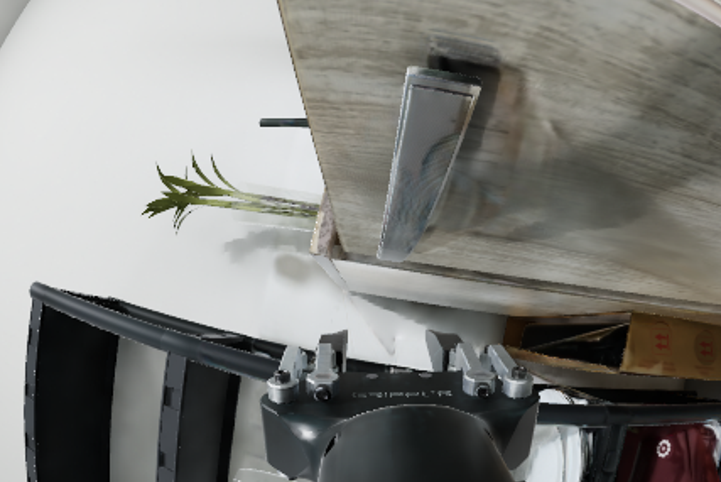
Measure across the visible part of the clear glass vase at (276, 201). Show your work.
True size ≈ 7.3 cm
Opposite edges: (273, 226), (278, 186)
Apparent size = √((278 − 273)² + (226 − 186)²) = 40 px
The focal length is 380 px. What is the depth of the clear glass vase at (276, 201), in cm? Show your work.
Depth = focal length × true size / apparent size = 380 × 7.3 / 40 = 69.3 cm
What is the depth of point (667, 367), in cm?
37.4
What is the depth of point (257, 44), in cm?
89.8
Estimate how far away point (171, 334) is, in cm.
49.2
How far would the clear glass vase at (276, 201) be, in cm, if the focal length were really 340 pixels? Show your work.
Depth = focal length × true size / apparent size = 340 × 7.3 / 40 = 62.0 cm
